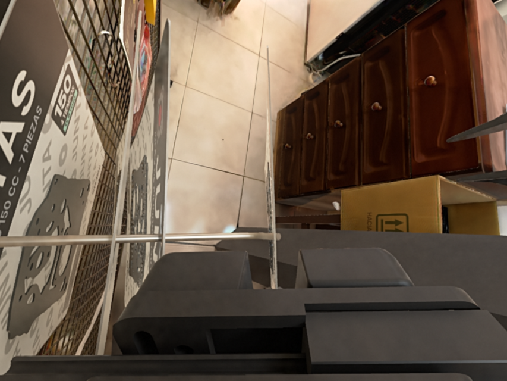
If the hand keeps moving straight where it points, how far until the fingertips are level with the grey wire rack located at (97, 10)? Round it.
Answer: About 9 inches, forward only.
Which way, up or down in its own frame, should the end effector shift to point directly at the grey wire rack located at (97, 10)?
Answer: Go up.
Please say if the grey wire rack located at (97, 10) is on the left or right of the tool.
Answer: Left.
